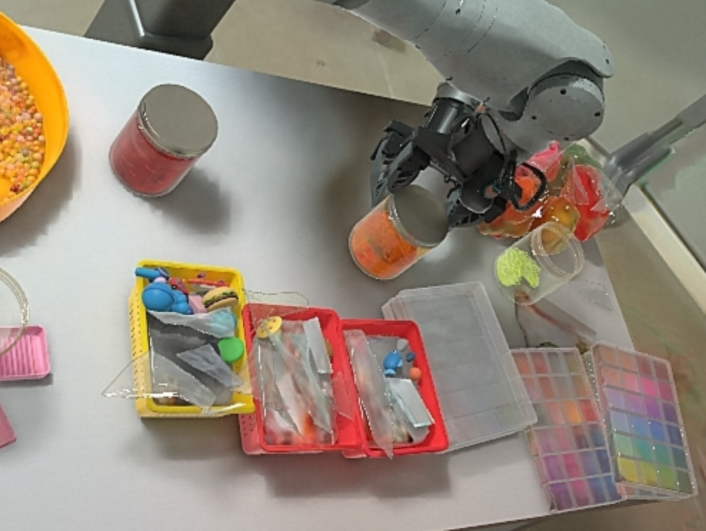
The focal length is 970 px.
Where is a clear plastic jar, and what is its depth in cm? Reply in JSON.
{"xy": [542, 261], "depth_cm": 126.3}
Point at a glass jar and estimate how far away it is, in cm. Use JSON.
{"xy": [137, 175], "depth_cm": 102.0}
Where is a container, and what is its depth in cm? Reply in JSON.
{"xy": [303, 377], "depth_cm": 96.5}
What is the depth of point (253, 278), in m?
1.084
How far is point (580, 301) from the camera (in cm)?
141.0
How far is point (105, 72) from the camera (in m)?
1.108
